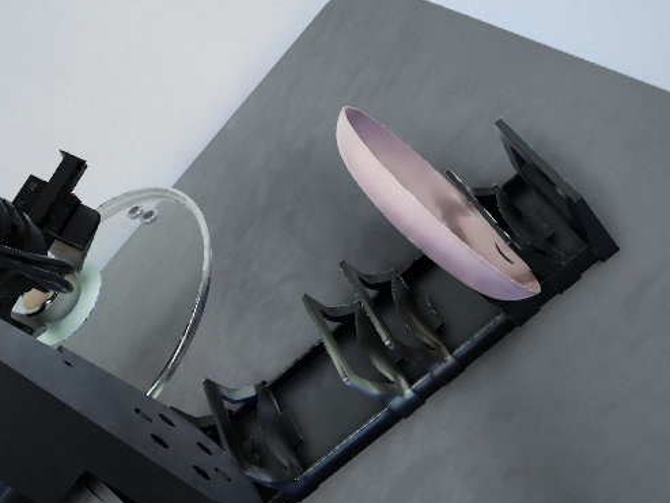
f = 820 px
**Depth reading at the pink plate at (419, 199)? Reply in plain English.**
Somewhere near 26.9 inches.

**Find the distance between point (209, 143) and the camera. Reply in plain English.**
41.1 inches, roughly.

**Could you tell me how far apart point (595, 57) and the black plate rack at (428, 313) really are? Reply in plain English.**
Around 33.3 inches.

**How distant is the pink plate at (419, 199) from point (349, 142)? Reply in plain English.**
I get 5.9 inches.

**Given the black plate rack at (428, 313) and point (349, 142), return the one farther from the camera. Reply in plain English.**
The black plate rack at (428, 313) is further away.

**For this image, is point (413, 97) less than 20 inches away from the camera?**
No

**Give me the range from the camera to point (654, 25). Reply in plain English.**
Point (654, 25) sits about 54.9 inches away.

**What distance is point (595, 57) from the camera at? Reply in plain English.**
Somewhere near 53.3 inches.

